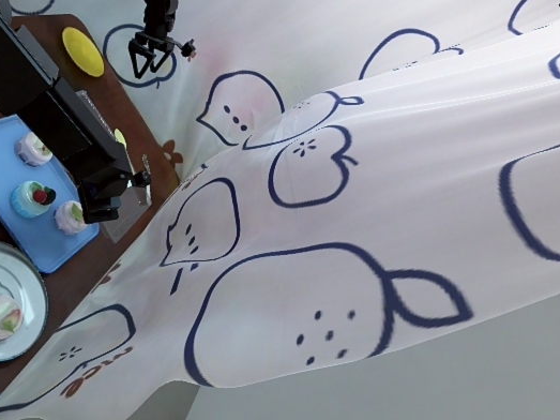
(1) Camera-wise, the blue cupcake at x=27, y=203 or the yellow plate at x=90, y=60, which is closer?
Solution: blue cupcake
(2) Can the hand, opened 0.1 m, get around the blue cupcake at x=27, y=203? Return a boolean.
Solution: true
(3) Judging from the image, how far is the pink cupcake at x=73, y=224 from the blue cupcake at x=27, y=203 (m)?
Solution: 0.108
